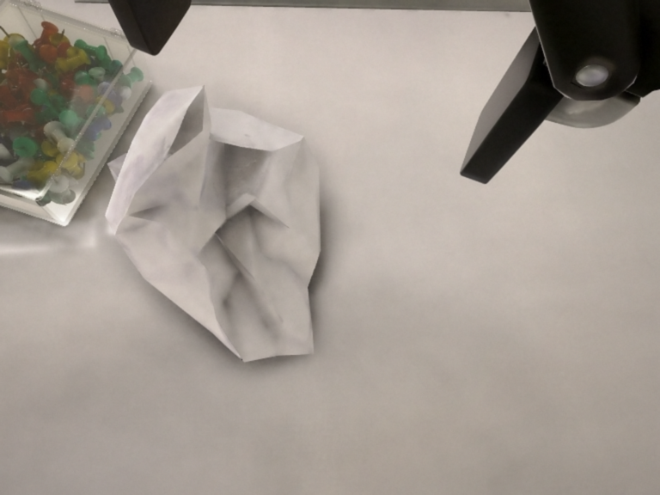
Along the camera's viewing axis, the spot at pixel [150, 202] is 14.7 centimeters out.
The spot at pixel [563, 24] and the spot at pixel [42, 350] are 20.3 centimeters apart.
Of the spot at pixel [563, 24] and the crumpled white paper @ [210, 186], the one with the larger depth is the crumpled white paper @ [210, 186].
